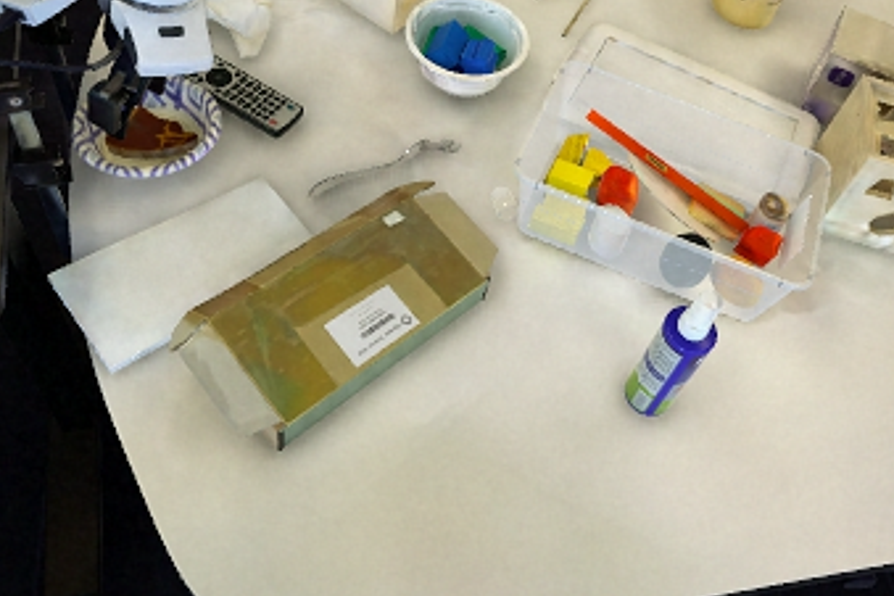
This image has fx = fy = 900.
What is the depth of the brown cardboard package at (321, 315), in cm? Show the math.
Actual size ≈ 31.0 cm
Edges: (211, 397), (463, 211)
Apparent size = sqrt((463 - 211)^2 + (397 - 211)^2) = 313 px
Distance from the camera = focal length * actual size / apparent size = 900 * 31.0 / 313 = 89.1 cm
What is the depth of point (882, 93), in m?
1.09
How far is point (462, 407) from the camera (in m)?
0.88
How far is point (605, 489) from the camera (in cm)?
85.7
